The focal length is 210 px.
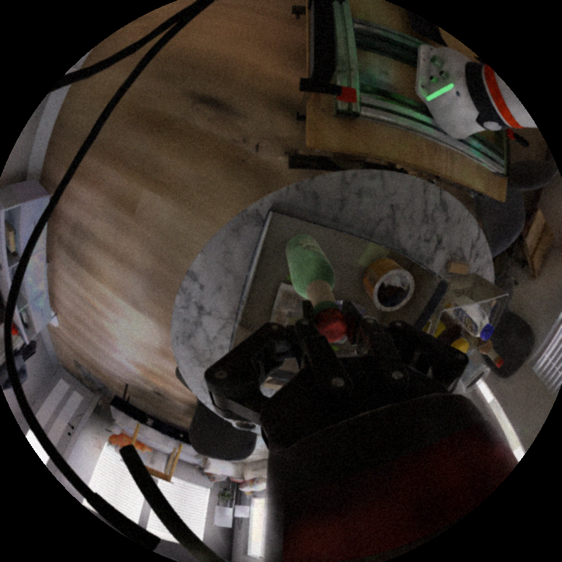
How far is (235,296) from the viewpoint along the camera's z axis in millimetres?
404

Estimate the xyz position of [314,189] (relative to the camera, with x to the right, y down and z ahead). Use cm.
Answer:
(5.5, -15.1, 31.4)

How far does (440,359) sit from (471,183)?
520 mm

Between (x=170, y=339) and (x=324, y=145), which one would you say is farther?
(x=170, y=339)

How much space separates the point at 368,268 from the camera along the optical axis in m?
0.364

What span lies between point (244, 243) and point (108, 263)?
1.468 m

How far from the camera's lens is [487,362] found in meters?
0.841

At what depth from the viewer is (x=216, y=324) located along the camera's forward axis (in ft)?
1.432

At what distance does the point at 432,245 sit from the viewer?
1.145 ft

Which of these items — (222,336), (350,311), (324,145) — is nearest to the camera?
(350,311)

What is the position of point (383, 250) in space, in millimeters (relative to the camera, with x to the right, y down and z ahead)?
(195, -58, 355)

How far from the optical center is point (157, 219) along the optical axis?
104.5 centimetres

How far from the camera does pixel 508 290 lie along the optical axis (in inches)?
27.85

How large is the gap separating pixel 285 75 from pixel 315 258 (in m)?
1.153

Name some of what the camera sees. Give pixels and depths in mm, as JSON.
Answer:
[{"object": "green bottle", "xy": [302, 265], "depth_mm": 213}]

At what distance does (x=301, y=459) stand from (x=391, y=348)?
0.070m

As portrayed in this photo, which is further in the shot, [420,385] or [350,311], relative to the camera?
[350,311]

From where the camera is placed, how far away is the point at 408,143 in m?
0.287
